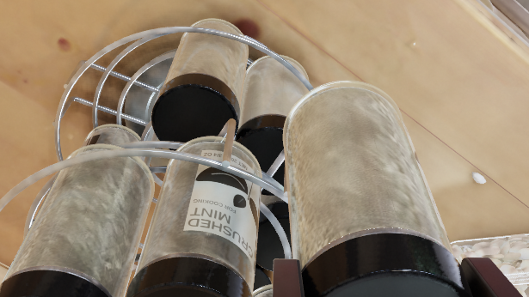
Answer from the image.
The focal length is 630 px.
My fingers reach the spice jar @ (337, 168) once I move 1 centimeter to the left, 3 centimeters up and 1 centimeter forward.
